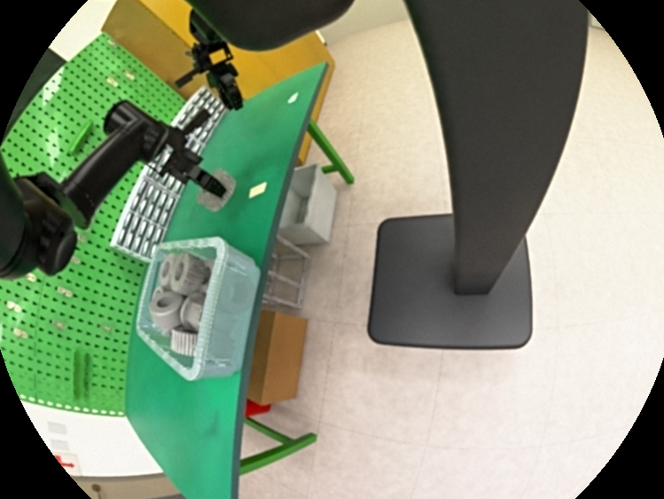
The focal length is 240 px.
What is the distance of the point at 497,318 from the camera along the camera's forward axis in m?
0.715

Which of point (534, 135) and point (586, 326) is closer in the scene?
point (534, 135)

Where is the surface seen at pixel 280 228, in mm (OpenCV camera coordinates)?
(-298, -120, 1365)

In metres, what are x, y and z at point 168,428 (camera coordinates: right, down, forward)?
(-0.543, 0.595, 0.509)

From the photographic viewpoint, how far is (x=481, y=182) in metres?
0.238

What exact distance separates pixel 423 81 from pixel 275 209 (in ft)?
6.771

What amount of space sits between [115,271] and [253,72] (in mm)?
1546

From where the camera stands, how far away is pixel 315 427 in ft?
3.643

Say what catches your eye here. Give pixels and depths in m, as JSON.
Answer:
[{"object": "metal stand", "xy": [292, 282], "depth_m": 1.398}, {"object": "clear bin", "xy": [230, 270], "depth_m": 0.443}, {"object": "white drawer cabinet", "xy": [138, 210], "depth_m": 0.806}]

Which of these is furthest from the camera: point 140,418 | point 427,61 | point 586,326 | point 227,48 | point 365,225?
point 365,225

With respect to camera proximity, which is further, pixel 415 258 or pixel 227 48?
pixel 415 258

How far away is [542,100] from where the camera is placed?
0.115 metres

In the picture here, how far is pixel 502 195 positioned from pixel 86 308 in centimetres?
140.8

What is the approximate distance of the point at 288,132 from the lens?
2.338 ft

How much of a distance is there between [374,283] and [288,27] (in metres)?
0.970

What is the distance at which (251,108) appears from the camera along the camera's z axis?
3.262 ft

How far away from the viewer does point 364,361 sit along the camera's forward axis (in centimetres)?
114.9

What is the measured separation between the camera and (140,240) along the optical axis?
81.7 centimetres
